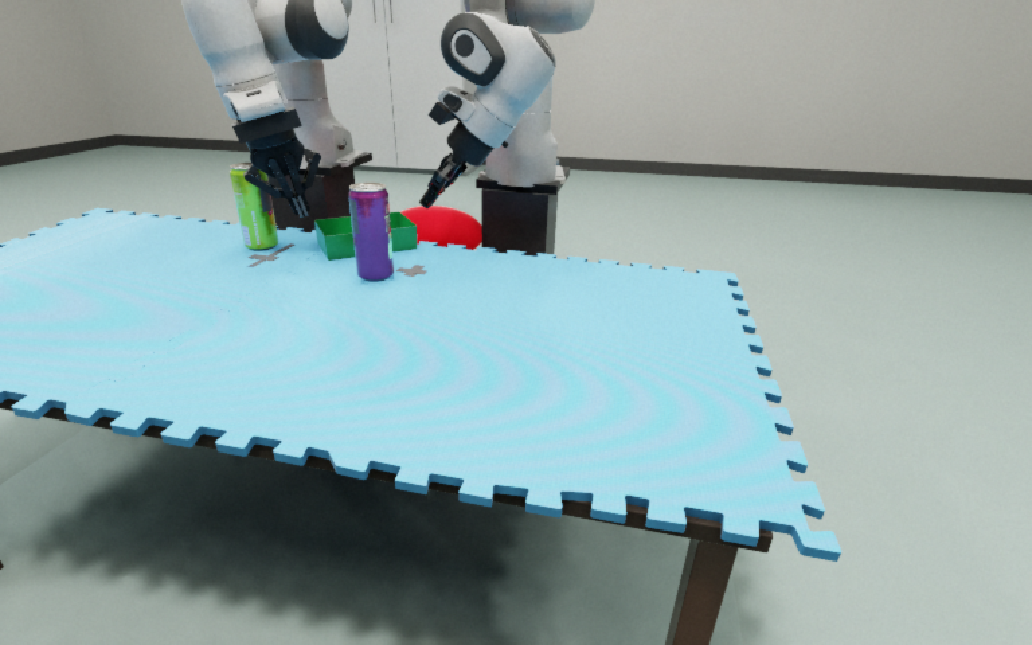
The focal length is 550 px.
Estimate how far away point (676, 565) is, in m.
0.871
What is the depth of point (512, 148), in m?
1.093
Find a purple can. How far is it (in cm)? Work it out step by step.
Location: (376, 262)
Endpoints: (367, 182), (377, 282)
Apparent span = sqrt((377 - 367)^2 + (282 - 182)^2) = 100 px
Physical span: about 15.3 cm
Distance from the camera = focal length * physical span / apparent span = 550 * 15.3 / 100 = 84.2 cm
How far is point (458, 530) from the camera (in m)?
0.930
